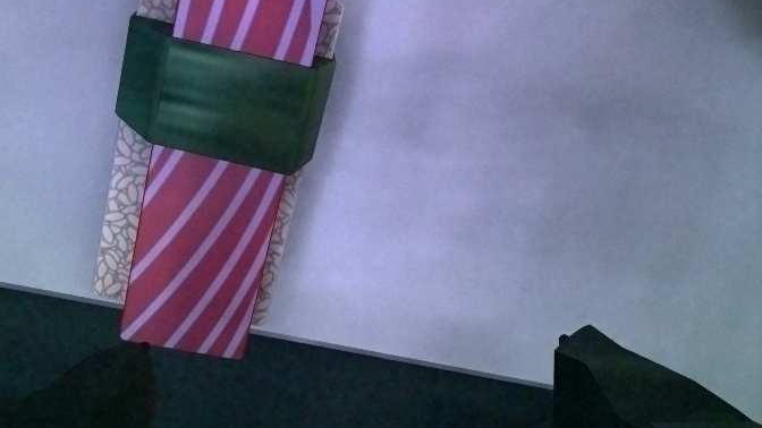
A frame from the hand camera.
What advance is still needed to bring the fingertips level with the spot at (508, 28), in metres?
About 0.075 m along the axis.
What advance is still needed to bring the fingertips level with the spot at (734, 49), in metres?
About 0.077 m along the axis.
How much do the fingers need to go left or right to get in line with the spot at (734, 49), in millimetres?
It's 88 mm to the right.
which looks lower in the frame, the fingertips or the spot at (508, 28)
In the frame, the fingertips appear lower than the spot at (508, 28).
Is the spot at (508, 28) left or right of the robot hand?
From what I can see, right.
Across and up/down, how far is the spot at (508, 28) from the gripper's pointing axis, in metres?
It's 0.037 m to the right and 0.022 m up in the gripper's frame.
